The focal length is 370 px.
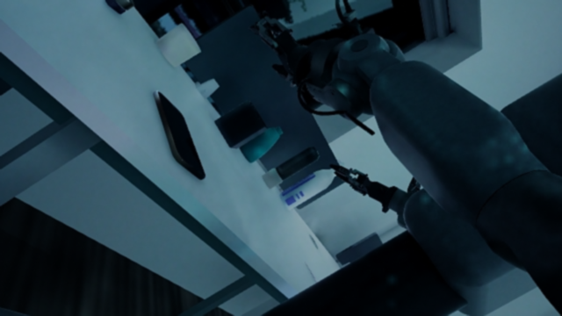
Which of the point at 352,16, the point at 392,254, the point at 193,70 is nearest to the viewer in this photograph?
the point at 352,16

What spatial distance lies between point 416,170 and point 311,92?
209mm

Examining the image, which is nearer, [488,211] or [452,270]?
[488,211]

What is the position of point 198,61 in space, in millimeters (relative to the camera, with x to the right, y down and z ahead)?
(-224, -264, 1020)

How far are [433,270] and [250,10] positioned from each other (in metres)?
0.773

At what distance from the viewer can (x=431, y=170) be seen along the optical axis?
32.0 centimetres

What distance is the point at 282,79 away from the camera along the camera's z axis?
3.720ft

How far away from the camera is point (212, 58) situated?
3.373 ft

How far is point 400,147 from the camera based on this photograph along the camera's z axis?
1.225ft

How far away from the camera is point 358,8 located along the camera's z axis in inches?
68.42

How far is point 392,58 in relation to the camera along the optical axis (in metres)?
0.417

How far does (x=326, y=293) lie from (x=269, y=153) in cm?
78.1

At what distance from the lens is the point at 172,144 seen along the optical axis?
569 millimetres

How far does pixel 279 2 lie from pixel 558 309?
5.404ft

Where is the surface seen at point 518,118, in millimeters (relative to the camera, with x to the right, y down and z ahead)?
(306, -50, 482)

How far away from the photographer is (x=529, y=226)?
242 millimetres

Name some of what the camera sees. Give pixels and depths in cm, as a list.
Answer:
- white cup (181, 47): 90.3 cm
- dark bottle (271, 176): 122.2 cm
- white pump bottle (291, 199): 132.9 cm
- black phone (175, 139): 58.7 cm
- black box (252, 124): 100.5 cm

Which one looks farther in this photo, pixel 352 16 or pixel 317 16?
pixel 317 16
